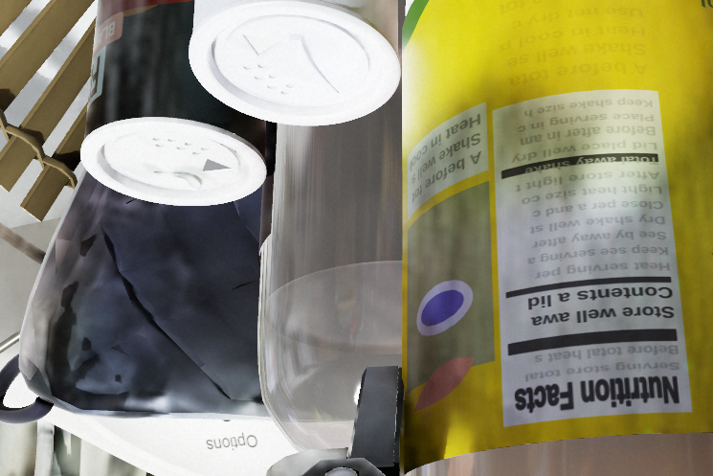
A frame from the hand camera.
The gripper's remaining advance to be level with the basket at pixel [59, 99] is 11 centimetres.
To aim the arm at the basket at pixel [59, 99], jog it 13 centimetres to the left and 4 centimetres up.
